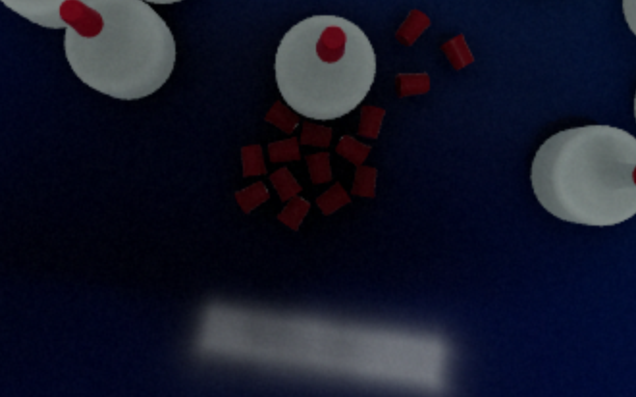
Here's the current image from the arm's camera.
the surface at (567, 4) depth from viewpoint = 15.3 centimetres.
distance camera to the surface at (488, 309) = 15.8 centimetres.
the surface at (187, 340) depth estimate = 15.2 centimetres.
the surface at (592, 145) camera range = 14.2 centimetres.
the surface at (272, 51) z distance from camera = 14.8 centimetres.
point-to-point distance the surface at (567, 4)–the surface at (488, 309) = 11.2 centimetres.
